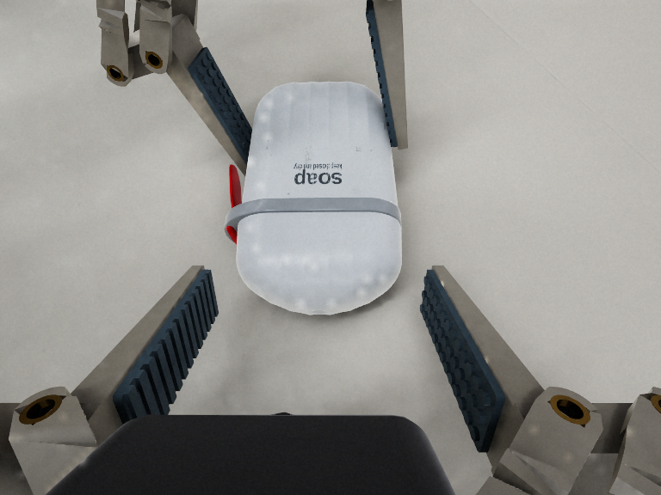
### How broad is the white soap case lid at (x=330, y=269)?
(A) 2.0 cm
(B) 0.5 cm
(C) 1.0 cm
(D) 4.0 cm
(D) 4.0 cm

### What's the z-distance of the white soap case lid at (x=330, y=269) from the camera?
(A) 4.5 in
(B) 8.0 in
(A) 4.5 in

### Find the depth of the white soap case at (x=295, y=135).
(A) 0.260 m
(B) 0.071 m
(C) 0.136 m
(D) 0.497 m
(C) 0.136 m

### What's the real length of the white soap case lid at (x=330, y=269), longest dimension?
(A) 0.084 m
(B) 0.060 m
(B) 0.060 m

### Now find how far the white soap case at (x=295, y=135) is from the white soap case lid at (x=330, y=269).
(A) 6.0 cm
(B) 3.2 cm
(A) 6.0 cm

